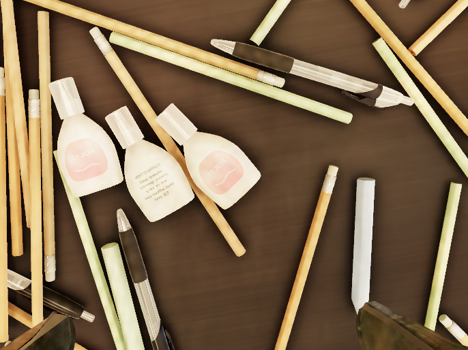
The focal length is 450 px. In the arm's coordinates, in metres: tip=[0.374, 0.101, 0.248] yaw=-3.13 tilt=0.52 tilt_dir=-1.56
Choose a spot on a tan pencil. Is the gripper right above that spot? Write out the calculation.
Tan pencil: pixel (10, 42)
Spot straight below the gripper: (205, 185)
Gap right in the picture ≈ -0.124 m
Gap up in the picture ≈ 0.098 m
Picture right, in the arm's axes = (cos(yaw), sin(yaw)) = (cos(-3.13), sin(-3.13)) = (-1.000, -0.012)
Picture up, in the arm's axes = (-sin(yaw), cos(yaw)) = (0.012, -1.000)
Move = gap right × picture right + gap up × picture up = -0.124 × (-1.000, -0.012) + 0.098 × (0.012, -1.000) = (0.125, -0.097) m
Goal = tip + move = (0.374, 0.101) + (0.125, -0.097) = (0.499, 0.004) m
Distance to move = √(0.125² + (-0.097)²) = 0.158 m
Lined up (within 0.02 m)? 0.158 ≥ 0.02, so no
